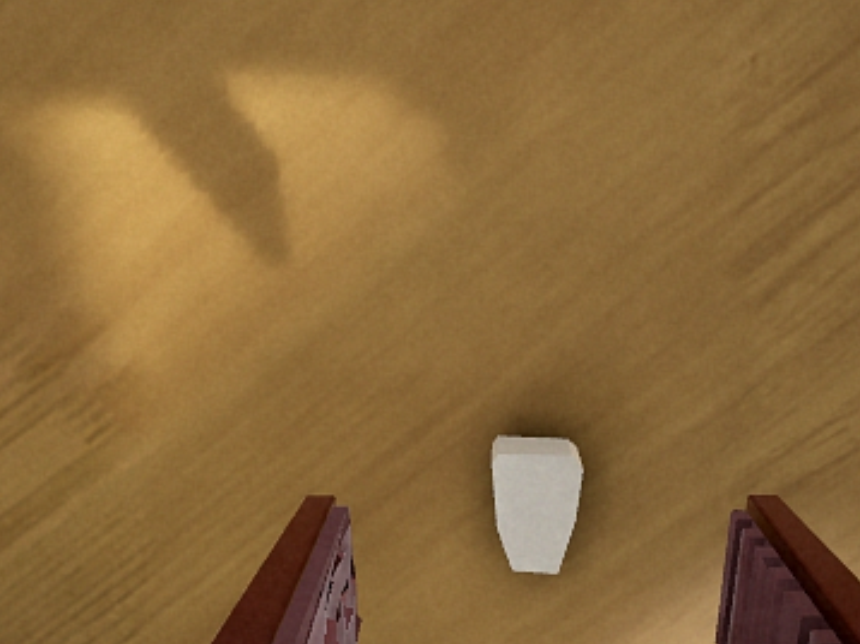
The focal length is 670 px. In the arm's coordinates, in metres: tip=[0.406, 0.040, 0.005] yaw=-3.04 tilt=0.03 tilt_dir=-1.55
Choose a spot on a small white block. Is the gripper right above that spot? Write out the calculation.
Small white block: pixel (532, 539)
Going straight down, the gripper lands at: (515, 390)
Gap right in the picture ≈ 0.005 m
Gap up in the picture ≈ -0.034 m
Picture right, in the arm's axes = (cos(yaw), sin(yaw)) = (cos(-3.04), sin(-3.04)) = (-0.995, -0.101)
Picture up, in the arm's axes = (-sin(yaw), cos(yaw)) = (0.101, -0.995)
Move = gap right * picture right + gap up * picture up = 0.005 * (-0.995, -0.101) + (-0.034) * (0.101, -0.995) = (-0.008, 0.033) m
Goal = tip + move = (0.406, 0.040) + (-0.008, 0.033) = (0.398, 0.073) m
Distance to move = sqrt((-0.008)^2 + 0.033^2) = 0.034 m
Lined up (within 0.02 m)? 0.034 >= 0.02, so no
